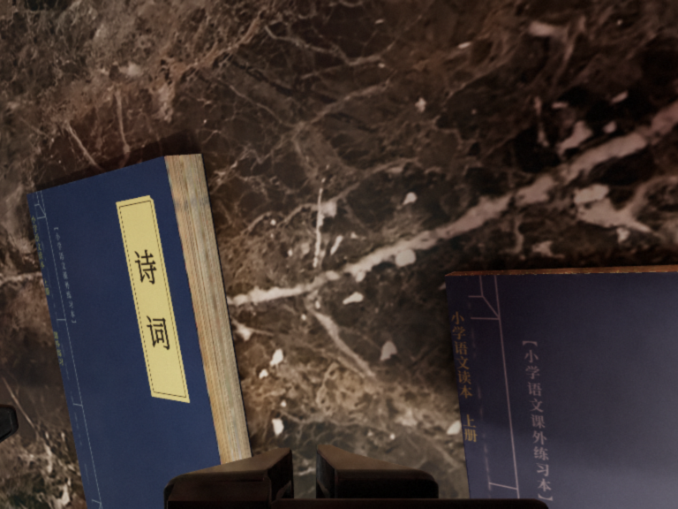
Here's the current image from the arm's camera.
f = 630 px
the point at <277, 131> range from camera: 24.4 cm.
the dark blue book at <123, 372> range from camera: 30.4 cm.
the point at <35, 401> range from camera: 38.2 cm.
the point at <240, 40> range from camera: 24.7 cm.
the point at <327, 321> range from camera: 24.6 cm.
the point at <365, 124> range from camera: 22.2 cm.
